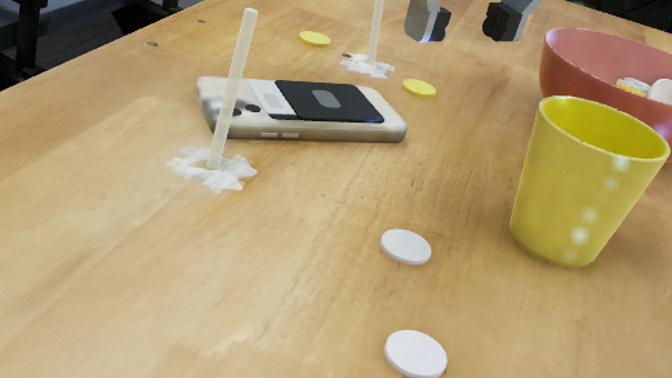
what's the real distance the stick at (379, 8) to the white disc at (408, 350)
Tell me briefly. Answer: Around 0.371 meters.
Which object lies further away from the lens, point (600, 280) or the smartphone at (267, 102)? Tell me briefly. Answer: That's the smartphone at (267, 102).
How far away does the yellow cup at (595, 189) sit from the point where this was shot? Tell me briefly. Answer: I'd estimate 0.404 meters.
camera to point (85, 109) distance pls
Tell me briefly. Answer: Maybe 0.472 meters.
